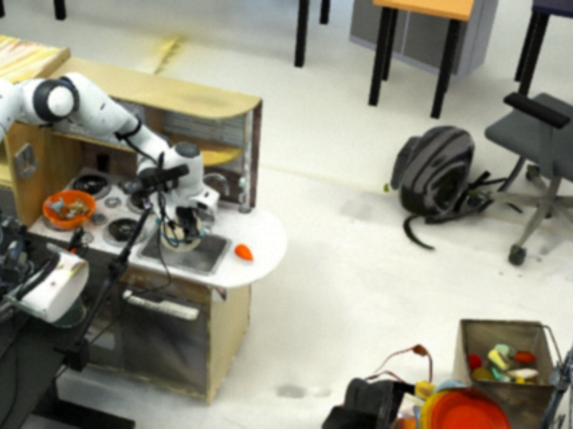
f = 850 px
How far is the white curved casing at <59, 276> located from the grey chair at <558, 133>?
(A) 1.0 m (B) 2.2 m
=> B
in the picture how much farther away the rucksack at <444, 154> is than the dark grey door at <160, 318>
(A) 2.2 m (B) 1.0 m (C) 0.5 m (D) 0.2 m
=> B
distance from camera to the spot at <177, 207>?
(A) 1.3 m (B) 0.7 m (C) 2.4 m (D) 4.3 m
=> C
